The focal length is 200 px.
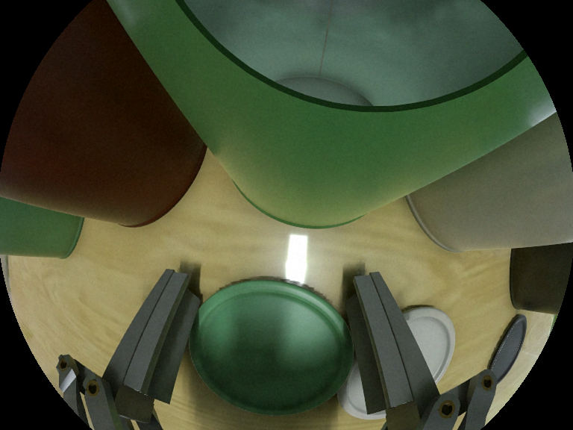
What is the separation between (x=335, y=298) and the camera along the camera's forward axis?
3.69 inches

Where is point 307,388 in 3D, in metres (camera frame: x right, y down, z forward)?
(0.011, 0.095, 0.080)

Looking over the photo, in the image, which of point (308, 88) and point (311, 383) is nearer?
point (311, 383)

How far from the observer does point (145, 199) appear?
0.08m

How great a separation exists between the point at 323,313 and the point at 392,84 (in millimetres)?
126

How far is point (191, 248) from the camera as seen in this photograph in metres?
0.10

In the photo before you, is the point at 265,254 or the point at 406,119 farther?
the point at 265,254

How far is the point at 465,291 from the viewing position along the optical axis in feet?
0.30

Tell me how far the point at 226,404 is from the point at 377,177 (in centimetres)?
14.6

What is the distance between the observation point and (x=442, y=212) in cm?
7.7

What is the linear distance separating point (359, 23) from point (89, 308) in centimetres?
25.7

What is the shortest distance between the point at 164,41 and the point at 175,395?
0.17m

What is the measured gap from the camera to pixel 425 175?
0.087 ft

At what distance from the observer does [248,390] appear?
0.08 metres

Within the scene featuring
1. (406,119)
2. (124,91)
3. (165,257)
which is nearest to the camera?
(406,119)

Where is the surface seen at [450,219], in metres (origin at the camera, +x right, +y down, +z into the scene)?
(0.079, 0.002, 0.074)

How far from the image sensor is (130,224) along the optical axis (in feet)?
0.30
